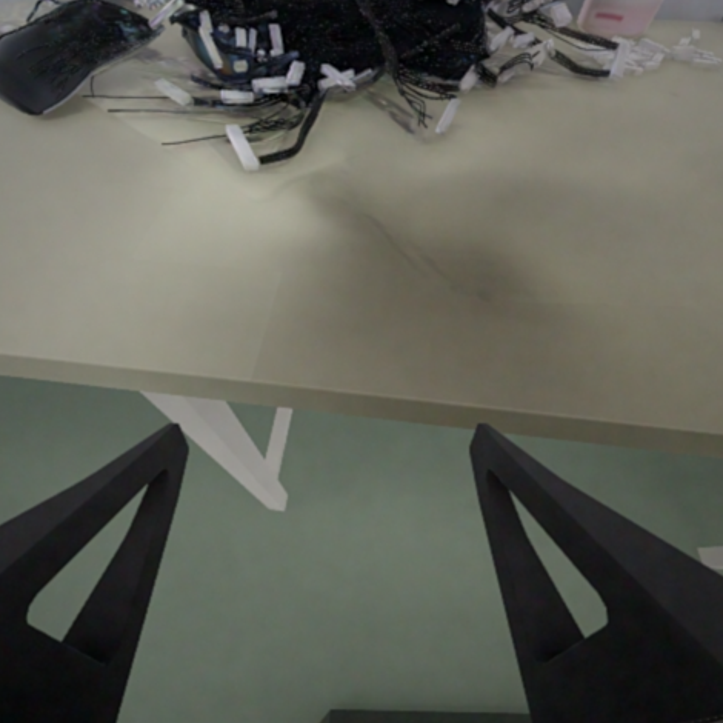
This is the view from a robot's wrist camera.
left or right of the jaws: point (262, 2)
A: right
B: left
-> B
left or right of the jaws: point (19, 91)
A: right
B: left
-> B
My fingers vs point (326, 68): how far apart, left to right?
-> left: 0.3 inches
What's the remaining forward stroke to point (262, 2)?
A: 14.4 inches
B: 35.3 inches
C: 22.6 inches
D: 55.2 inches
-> A
